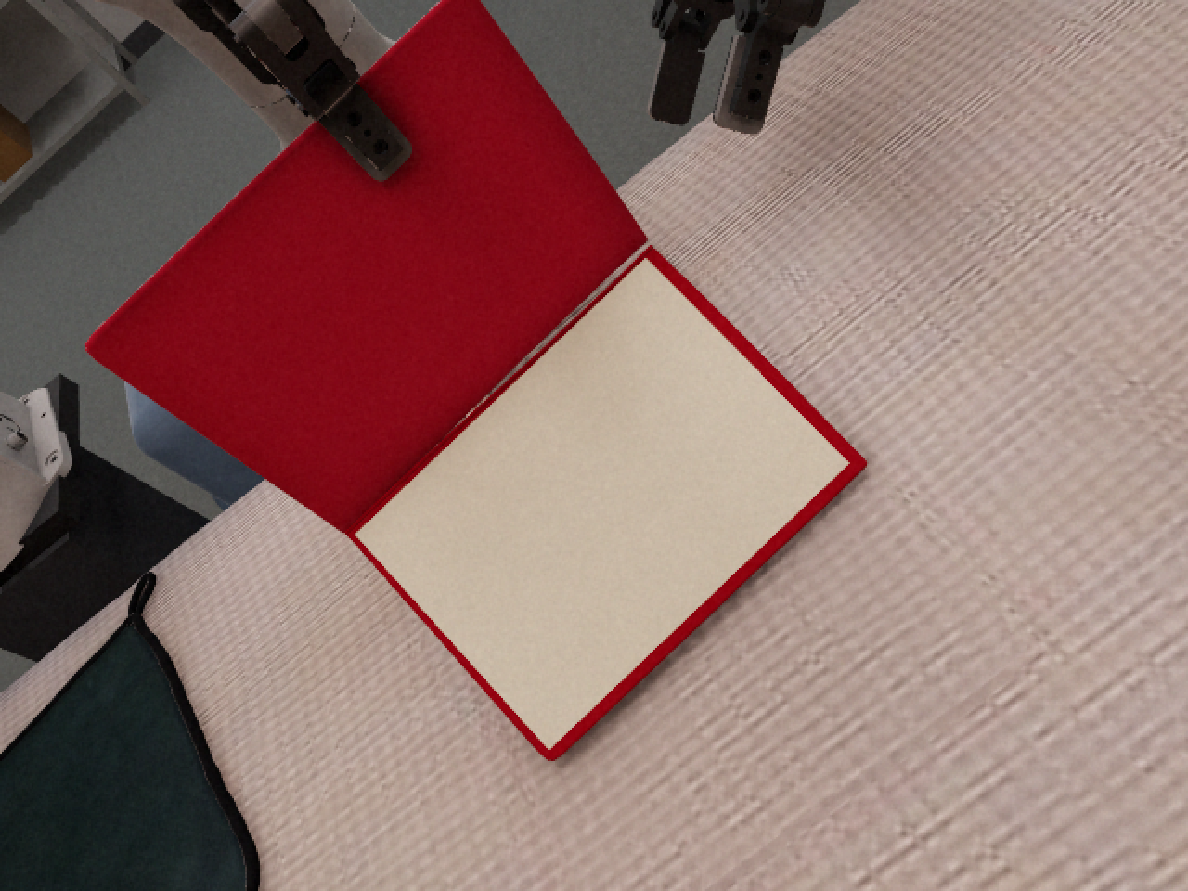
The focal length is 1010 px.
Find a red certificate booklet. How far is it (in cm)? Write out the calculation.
Location: (578, 533)
Edge pixels: (271, 163), (707, 618)
Apparent size = √((707 − 271)² + (618 − 163)²) = 630 px
True size ≈ 29.2 cm
Depth = focal length × true size / apparent size = 1010 × 29.2 / 630 = 46.8 cm
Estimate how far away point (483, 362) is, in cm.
51.0
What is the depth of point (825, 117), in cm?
65.7
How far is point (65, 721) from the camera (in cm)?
73.6
